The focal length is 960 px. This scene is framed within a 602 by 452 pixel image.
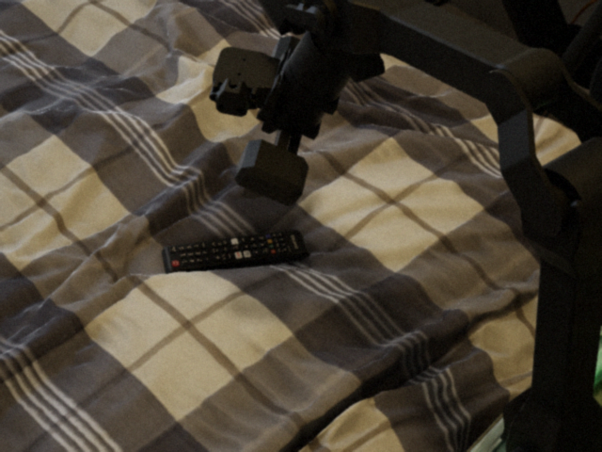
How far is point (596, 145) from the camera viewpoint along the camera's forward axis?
0.66m

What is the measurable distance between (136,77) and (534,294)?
598 millimetres

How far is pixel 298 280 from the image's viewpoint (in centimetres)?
108.4

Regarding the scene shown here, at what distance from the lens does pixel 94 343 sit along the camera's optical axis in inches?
39.71

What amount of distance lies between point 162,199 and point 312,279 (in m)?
0.22

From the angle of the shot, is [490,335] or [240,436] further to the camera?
[490,335]

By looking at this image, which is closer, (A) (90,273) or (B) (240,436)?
(B) (240,436)

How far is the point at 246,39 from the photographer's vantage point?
4.368ft

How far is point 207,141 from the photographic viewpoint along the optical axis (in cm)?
124.1

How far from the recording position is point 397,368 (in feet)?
3.33

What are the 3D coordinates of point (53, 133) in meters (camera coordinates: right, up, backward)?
(-0.313, 0.117, -1.212)

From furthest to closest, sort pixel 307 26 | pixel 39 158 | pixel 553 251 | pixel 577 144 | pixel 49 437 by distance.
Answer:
pixel 577 144
pixel 39 158
pixel 49 437
pixel 307 26
pixel 553 251

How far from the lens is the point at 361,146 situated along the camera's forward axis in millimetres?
1210

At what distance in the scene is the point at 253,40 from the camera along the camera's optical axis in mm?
1330

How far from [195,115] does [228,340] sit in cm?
35.0

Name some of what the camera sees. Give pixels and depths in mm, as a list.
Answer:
- black remote (236,250): 1115 mm

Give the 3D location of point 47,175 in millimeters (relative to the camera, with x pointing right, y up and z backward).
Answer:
(-310, 62, -1172)

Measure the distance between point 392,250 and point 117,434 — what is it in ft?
1.27
